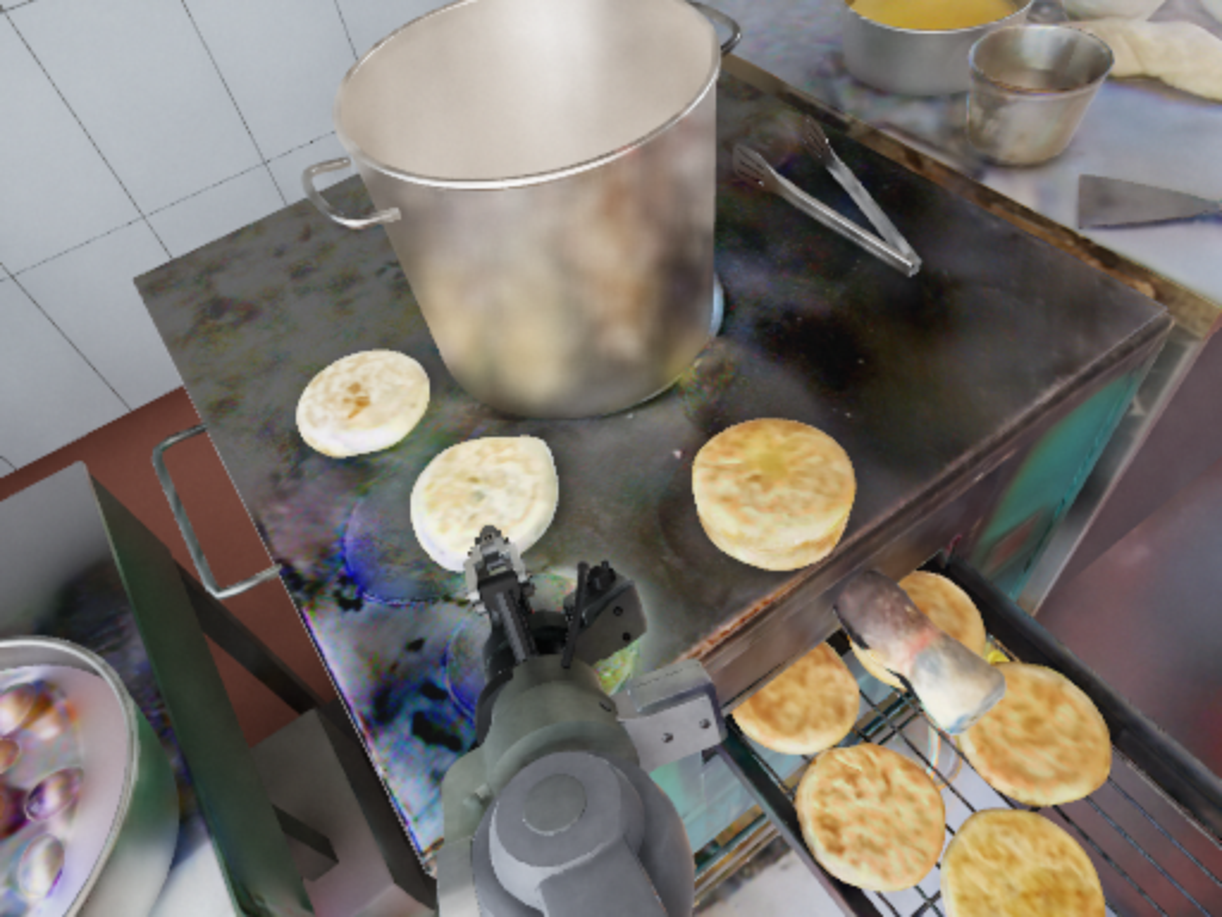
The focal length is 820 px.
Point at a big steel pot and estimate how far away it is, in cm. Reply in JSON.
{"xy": [557, 292], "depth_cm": 60.2}
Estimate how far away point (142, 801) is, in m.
0.611
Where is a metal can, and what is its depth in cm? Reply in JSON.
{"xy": [1060, 79], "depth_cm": 91.8}
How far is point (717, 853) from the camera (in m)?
1.057
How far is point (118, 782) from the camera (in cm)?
63.1
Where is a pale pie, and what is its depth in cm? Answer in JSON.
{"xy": [442, 526], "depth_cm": 64.1}
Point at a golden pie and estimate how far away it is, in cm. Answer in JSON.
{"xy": [784, 497], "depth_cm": 59.2}
